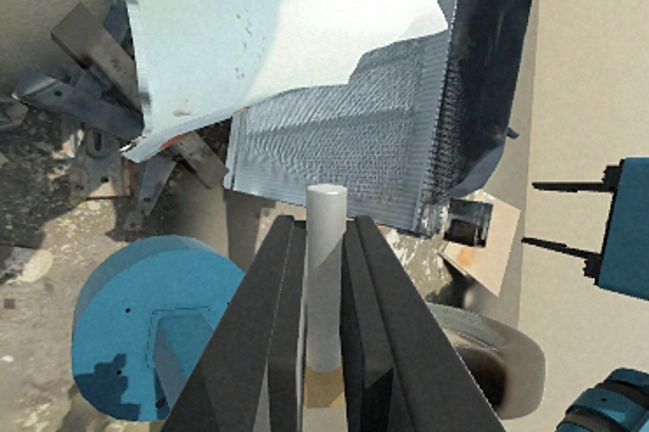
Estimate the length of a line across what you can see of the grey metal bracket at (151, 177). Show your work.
Physical size ≈ 20.7 cm
Edges: (134, 210), (162, 157)
Apparent size = √((162 − 134)² + (210 − 157)²) = 60 px
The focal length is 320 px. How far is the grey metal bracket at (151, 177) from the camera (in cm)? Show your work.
Distance from the camera = focal length × physical size / apparent size = 320 × 20.7 / 60 = 110.4 cm
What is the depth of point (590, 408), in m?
0.370
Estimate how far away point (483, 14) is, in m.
0.497
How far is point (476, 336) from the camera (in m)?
1.544
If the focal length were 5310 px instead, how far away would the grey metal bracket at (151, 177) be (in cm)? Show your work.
Distance from the camera = focal length × physical size / apparent size = 5310 × 20.7 / 60 = 1832.0 cm
